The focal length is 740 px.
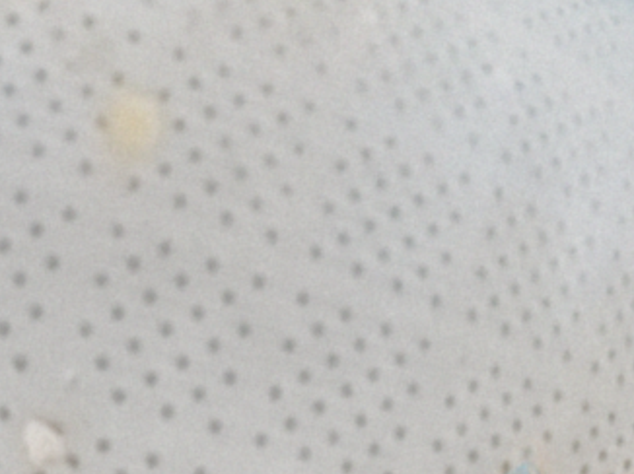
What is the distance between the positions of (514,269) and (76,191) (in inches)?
5.32

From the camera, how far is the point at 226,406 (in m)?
0.191

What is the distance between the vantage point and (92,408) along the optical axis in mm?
178

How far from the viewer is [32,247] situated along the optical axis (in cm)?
18.0

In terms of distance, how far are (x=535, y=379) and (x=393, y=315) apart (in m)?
0.055

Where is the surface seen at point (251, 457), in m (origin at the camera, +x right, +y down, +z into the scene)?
(-0.017, 0.059, 0.191)

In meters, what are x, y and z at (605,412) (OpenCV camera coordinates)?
(0.101, 0.057, 0.239)

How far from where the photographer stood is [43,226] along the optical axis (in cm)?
18.2

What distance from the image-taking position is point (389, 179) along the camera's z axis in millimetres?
221

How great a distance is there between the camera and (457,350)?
0.220 meters

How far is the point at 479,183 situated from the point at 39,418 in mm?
149

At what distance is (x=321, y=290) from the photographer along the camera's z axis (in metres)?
0.207

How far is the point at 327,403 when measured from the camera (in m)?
0.202

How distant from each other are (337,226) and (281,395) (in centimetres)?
5.0

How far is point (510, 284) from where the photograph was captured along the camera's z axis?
9.10 inches

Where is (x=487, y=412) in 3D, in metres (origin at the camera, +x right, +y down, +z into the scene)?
(0.053, 0.052, 0.220)
